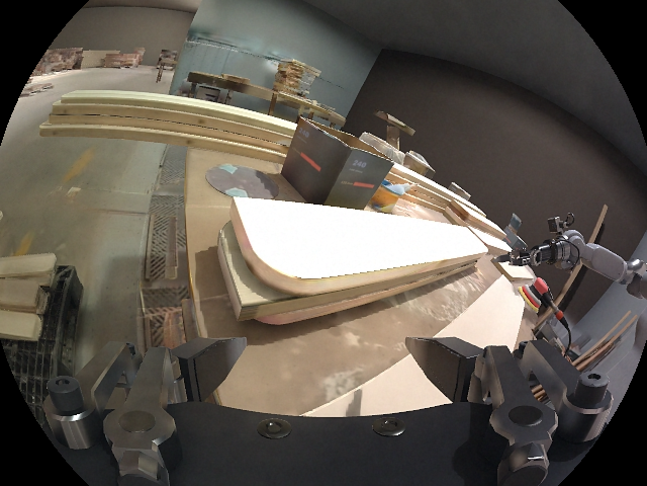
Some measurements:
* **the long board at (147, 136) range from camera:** 31 centimeters
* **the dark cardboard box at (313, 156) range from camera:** 35 centimeters
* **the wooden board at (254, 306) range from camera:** 14 centimeters
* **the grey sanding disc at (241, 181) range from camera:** 33 centimeters
